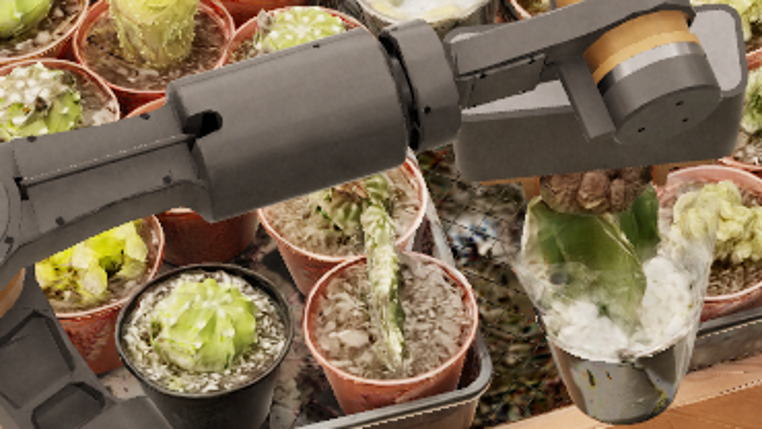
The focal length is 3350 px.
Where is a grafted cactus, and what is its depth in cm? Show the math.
Position in the image: (620, 246)
Edges: (515, 273), (701, 308)
Apparent size = sqrt((701 - 515)^2 + (308 - 273)^2) = 189 px
Physical size: about 10.3 cm
Depth = focal length * physical size / apparent size = 3350 * 10.3 / 189 = 182.6 cm
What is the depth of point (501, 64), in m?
1.42
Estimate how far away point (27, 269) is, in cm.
141.7
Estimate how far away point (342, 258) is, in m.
1.94
